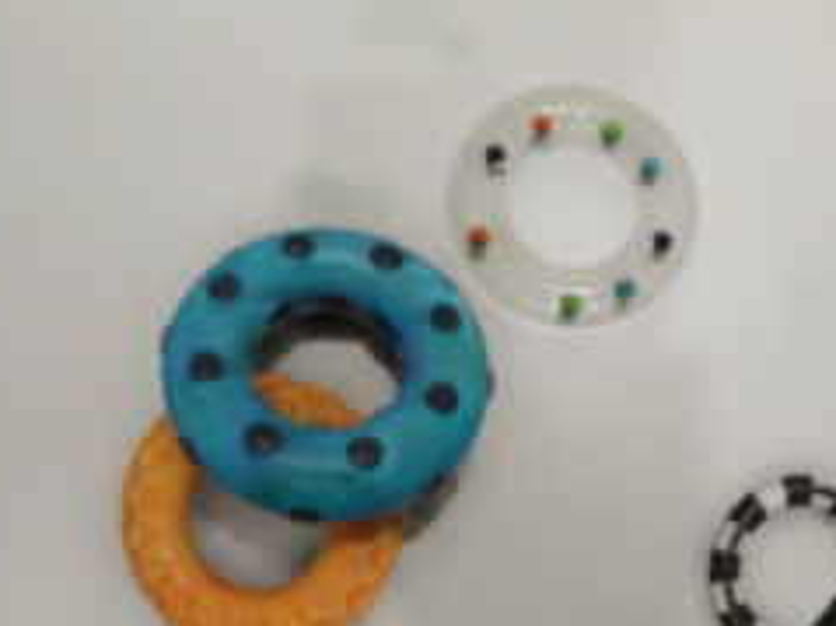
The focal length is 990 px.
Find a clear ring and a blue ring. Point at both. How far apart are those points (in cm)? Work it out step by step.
Clear ring: pixel (480, 194), depth: about 30.6 cm
Blue ring: pixel (393, 473), depth: about 25.9 cm
Difference in the image plane: about 8.2 cm
Depth difference = 30.6 - 25.9 = 4.7 cm
Straight-line distance = sqrt(difference in the image plane^2 + depth difference^2) = sqrt(8.2^2 + 4.7^2) = 9.5 cm
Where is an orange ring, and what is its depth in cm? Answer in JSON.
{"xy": [201, 613], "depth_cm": 27.7}
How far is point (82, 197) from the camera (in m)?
0.35
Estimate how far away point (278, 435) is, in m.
0.26
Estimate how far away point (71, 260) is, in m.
0.34
